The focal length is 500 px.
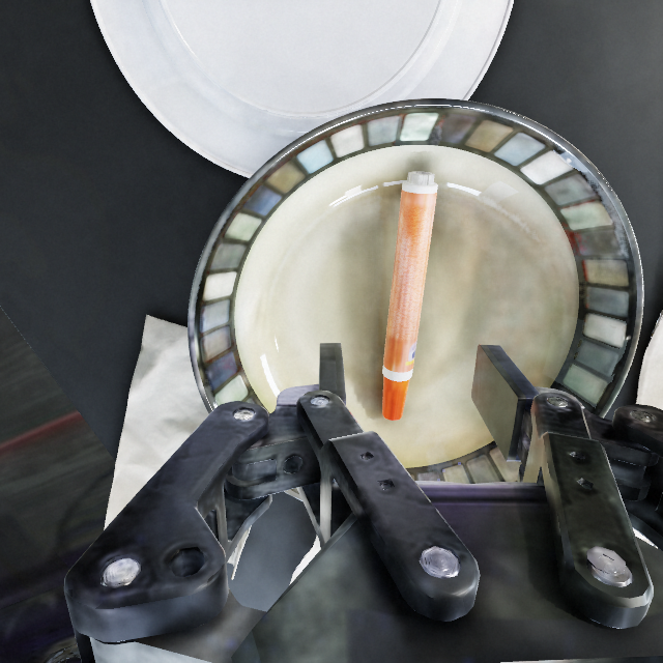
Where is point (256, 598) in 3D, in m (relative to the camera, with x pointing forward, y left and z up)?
(0.363, 0.055, -0.194)

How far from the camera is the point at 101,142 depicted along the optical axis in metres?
0.245

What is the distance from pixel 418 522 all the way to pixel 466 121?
16.3 centimetres

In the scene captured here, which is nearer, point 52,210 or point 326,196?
point 326,196

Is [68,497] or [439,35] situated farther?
[68,497]

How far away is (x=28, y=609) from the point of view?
1.345 meters

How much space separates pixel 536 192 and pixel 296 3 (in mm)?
132

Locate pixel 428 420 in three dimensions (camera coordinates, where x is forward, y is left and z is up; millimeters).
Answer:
(285, -55, -51)

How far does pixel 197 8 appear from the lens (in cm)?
21.4

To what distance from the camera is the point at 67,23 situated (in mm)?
226

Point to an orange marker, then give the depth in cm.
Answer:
(407, 320), 24.7 cm

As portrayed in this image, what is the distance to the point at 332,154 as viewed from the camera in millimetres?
206

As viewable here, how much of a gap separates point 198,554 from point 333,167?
174 mm

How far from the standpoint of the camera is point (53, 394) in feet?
3.611

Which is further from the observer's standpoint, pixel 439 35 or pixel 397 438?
pixel 397 438

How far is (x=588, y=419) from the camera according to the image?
0.131m

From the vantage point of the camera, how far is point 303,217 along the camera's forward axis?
0.237 m
